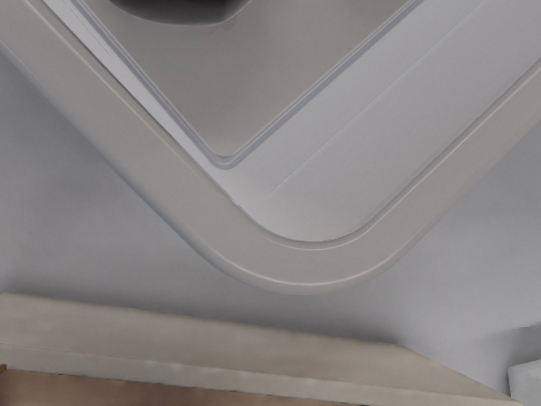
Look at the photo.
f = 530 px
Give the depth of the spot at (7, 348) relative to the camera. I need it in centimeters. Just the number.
10.1

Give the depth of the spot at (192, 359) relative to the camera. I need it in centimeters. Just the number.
11.2

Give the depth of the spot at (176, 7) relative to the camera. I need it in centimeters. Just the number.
14.0

